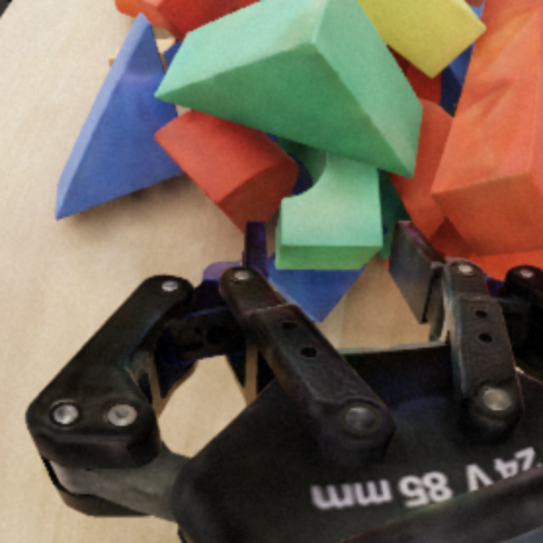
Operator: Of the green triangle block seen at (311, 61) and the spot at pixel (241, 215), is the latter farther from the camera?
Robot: Yes.
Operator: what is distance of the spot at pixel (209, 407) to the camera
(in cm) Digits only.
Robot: 21.2
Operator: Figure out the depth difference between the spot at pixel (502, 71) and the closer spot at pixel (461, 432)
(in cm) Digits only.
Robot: 7.3
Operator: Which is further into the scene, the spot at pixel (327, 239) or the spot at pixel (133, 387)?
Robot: spot at pixel (327, 239)
